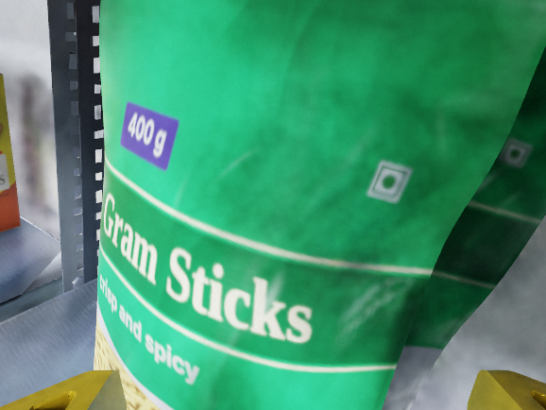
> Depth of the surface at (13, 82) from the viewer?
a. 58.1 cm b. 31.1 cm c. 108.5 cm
a. 58.1 cm
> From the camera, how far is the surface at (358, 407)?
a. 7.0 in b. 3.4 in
a. 7.0 in
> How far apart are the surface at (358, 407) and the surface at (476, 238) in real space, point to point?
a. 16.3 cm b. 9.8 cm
b. 9.8 cm
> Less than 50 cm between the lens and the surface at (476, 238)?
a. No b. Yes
b. Yes
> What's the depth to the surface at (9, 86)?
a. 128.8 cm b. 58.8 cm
b. 58.8 cm
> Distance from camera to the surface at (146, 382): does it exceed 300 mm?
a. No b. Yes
a. No
